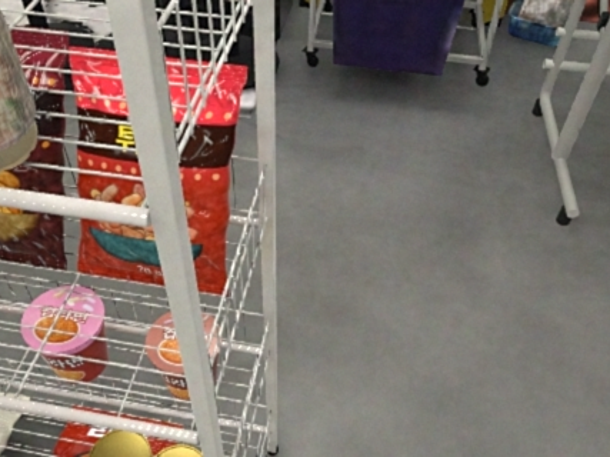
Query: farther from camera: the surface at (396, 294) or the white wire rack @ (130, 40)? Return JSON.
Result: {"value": "surface at (396, 294)"}
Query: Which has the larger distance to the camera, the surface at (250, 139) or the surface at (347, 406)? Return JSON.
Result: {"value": "surface at (250, 139)"}
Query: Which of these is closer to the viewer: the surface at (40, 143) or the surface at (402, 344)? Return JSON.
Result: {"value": "surface at (40, 143)"}
